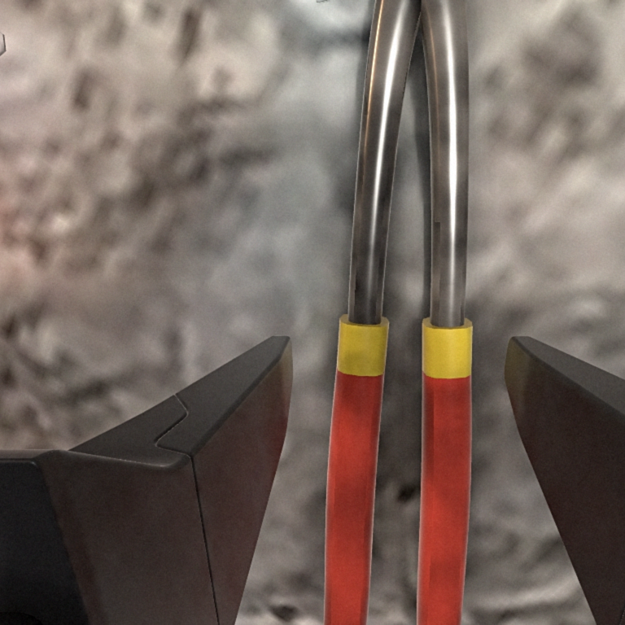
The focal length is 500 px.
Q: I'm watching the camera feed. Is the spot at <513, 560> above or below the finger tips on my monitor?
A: The spot at <513, 560> appears below the finger tips in the photo.
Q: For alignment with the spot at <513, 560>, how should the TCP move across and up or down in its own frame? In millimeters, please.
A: It's 35 mm to the right and 70 mm down.
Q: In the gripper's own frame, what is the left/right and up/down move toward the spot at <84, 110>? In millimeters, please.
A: In the gripper frame, pointing the fingers straight at the spot at <84, 110> calls for a shift of 78 mm to the left and 49 mm up.
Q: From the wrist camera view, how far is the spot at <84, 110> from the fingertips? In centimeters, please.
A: 10.1 cm.
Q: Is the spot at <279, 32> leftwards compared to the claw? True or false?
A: true
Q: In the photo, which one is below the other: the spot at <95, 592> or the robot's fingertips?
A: In the photo, the spot at <95, 592> is below the robot's fingertips.
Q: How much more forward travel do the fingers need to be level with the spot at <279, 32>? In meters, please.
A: Approx. 0.039 m.
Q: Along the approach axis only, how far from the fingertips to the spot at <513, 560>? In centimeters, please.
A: Close to 0.6 cm.
